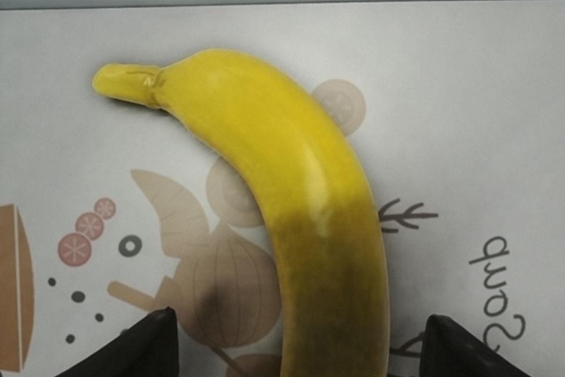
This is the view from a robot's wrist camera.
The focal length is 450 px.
What lateral correction lines the TCP up with the yellow banana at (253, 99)? I need it in cm.
1.4 centimeters to the left or so.

Before approaching the surface at (347, 253), how far must I move horizontally and vertically to be lined up? I need it in cm.
Slide 1.2 centimeters to the right and 2.2 centimeters up.

to reach the surface at (31, 72) do the jaws go right? True or false?
false

As seen by the hand camera, should the hand move up or down to line up on the surface at (31, 72)?
Looks like up.

remaining TCP advance to the yellow banana? I need it in cm.
Still 2.3 centimeters.

